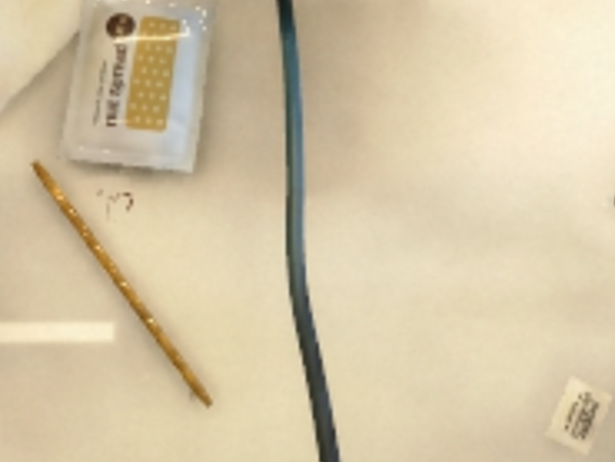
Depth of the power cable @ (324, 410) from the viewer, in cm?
That's 42.5 centimeters.
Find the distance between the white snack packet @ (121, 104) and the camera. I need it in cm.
60.1 centimeters from the camera.
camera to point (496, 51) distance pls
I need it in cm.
61.8 centimeters, roughly.
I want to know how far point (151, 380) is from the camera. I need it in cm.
Roughly 59.2 centimeters from the viewpoint.
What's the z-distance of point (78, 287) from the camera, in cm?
Point (78, 287) sits about 59.9 centimeters away.
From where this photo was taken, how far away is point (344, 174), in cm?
It's about 60.8 centimeters away.
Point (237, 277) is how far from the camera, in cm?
It's about 60.0 centimeters away.
